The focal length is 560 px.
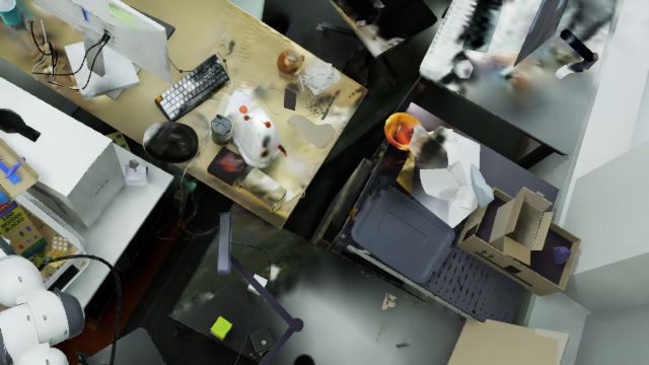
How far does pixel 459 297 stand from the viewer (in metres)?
2.193

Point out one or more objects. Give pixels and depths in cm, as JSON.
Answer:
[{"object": "keyboard", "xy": [211, 75], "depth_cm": 234.0}, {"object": "lime puzzle cube", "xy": [223, 325], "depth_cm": 195.4}, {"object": "black box", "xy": [224, 163], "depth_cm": 219.8}]

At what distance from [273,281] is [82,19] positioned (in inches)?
46.28

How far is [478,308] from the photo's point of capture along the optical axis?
7.197ft

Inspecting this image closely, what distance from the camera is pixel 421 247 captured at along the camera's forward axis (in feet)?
7.174

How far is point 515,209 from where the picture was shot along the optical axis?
6.771 ft

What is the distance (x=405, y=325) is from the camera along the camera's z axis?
86.85 inches

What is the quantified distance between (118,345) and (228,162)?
0.776 m

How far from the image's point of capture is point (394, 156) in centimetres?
234.8

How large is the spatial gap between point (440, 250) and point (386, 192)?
1.017ft

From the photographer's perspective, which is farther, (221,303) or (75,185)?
(221,303)

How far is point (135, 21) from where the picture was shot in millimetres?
1861

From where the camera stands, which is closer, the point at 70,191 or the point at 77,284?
the point at 70,191

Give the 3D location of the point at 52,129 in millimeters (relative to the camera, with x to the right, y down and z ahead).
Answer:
(-886, -173, 1829)

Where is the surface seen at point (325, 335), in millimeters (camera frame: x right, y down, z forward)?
(2, 578, 2129)

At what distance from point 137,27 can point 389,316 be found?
4.608 ft

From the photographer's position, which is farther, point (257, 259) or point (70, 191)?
point (257, 259)

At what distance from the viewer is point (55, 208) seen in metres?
2.085
